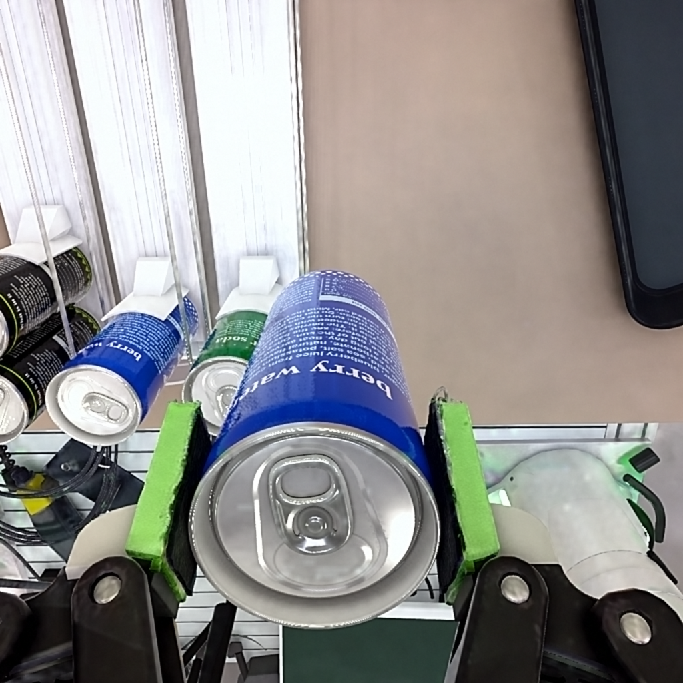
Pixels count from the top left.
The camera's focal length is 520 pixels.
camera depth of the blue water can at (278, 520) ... 4 in
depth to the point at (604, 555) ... 20 in
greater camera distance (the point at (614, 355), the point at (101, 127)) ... the point at (614, 355)
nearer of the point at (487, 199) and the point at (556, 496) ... the point at (487, 199)
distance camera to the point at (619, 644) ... 3 in
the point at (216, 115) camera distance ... 14 in
